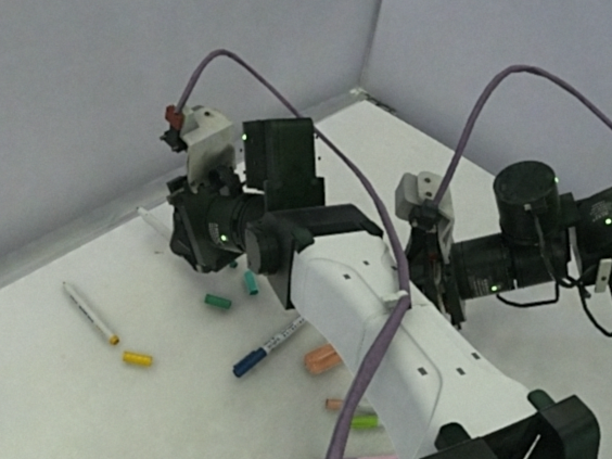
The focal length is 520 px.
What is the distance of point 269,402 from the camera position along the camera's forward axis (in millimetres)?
535

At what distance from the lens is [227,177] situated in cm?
46.9

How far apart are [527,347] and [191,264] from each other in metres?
0.452

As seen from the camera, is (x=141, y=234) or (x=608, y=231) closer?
(x=608, y=231)

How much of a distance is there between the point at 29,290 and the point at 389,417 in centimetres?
48.9

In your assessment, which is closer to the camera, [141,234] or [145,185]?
[141,234]

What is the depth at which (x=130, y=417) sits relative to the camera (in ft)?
1.600

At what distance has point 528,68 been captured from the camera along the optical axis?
0.417 m

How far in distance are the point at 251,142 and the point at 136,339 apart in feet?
0.907

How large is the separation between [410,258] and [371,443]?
0.649ft

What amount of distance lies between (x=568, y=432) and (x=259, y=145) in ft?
1.021

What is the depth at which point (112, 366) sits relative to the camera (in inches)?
20.63

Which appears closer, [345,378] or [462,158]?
[345,378]

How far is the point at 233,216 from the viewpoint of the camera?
459mm

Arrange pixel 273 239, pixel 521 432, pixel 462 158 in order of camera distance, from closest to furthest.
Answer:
1. pixel 521 432
2. pixel 273 239
3. pixel 462 158

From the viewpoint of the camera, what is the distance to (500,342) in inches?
25.60

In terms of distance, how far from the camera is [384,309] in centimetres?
27.7

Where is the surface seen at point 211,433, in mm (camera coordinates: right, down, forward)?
(-90, 208, 495)

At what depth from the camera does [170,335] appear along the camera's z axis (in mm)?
569

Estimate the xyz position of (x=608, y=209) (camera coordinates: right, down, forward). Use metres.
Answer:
(0.280, -0.014, 0.428)

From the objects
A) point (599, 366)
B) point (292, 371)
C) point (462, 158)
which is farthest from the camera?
point (462, 158)

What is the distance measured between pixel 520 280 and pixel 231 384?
312 millimetres

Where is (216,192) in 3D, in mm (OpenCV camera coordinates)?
(-87, -36, 500)
